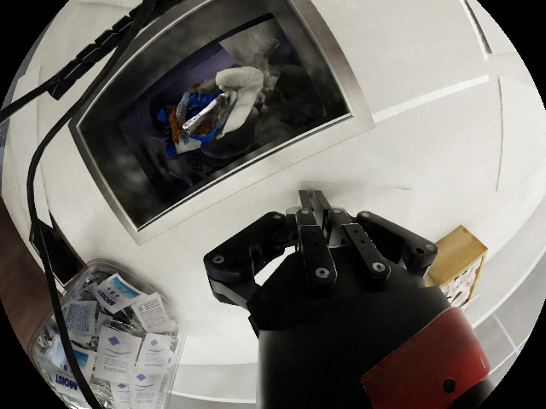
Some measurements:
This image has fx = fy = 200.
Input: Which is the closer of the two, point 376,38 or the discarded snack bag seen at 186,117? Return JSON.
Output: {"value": "point 376,38"}
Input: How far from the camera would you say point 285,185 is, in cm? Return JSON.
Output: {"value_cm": 17.3}
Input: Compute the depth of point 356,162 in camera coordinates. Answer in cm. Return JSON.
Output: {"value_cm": 16.3}
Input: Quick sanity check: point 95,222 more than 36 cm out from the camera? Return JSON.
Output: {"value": false}
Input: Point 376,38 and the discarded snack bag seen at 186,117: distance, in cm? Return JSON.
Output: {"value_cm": 29.3}
